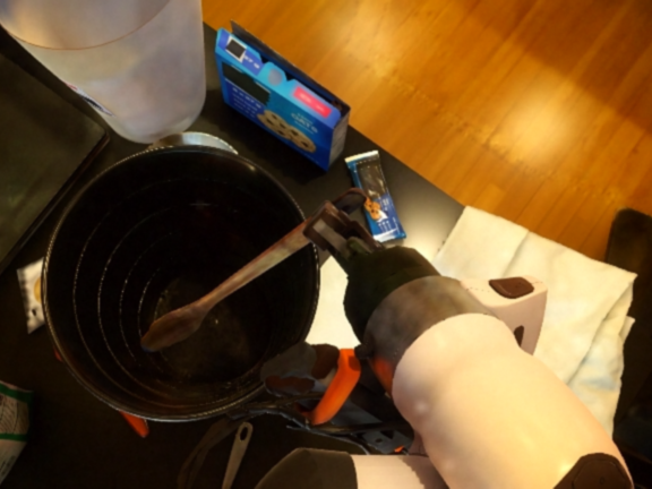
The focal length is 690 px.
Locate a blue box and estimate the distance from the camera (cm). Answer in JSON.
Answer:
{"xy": [323, 114], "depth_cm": 87.2}

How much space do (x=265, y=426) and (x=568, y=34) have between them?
154.5 cm

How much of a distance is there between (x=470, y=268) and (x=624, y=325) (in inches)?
8.57

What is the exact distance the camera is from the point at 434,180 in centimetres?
183.0

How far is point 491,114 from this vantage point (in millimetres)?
1890

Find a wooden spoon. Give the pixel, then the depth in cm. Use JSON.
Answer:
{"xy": [176, 327], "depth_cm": 72.5}

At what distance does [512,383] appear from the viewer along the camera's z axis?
372 millimetres

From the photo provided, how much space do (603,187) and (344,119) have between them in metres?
1.182

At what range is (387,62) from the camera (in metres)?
1.923

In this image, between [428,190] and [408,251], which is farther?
[428,190]

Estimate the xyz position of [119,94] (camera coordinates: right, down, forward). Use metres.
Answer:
(-0.245, -0.178, 0.816)

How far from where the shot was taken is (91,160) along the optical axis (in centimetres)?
99.7

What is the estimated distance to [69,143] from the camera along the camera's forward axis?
0.985 metres

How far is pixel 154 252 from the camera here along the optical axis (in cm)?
88.2

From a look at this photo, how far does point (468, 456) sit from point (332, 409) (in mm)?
130

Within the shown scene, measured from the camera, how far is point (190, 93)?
3.043ft

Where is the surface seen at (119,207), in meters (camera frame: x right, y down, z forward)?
(-0.231, -0.041, 0.768)

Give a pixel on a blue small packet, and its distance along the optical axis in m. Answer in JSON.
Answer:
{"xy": [383, 202], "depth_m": 0.985}

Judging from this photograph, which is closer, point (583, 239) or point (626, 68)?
point (583, 239)

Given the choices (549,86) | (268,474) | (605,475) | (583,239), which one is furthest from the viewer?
(549,86)

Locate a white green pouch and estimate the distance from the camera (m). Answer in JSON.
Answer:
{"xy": [7, 417], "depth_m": 0.809}
